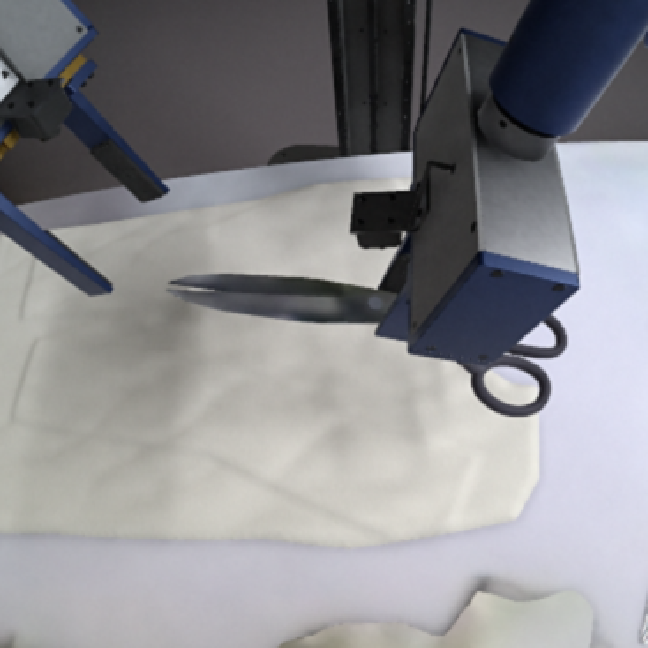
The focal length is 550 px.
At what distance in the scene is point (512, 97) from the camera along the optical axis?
0.190 meters

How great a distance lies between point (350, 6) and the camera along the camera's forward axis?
779 millimetres

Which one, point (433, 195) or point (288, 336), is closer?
point (433, 195)

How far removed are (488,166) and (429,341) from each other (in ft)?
0.269

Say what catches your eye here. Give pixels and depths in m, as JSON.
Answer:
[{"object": "black handled scissors", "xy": [248, 299], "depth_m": 0.363}]

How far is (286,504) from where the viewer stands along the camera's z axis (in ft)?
1.457

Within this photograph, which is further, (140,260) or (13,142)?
(140,260)

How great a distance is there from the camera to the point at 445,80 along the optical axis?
0.268 m

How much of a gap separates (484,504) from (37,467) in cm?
41.0

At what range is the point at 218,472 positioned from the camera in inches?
18.17

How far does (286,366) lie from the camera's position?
50.4 cm

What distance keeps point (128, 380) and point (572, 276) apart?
16.94 inches

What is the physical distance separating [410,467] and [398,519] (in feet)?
0.153

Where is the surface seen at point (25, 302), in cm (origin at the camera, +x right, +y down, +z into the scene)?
(-33.9, -1.9, 56.1)

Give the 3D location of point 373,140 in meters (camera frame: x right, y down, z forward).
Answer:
(0.092, -0.349, 1.001)

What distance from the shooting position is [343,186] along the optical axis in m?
0.598

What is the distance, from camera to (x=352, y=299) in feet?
1.233

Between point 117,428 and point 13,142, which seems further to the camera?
point 117,428
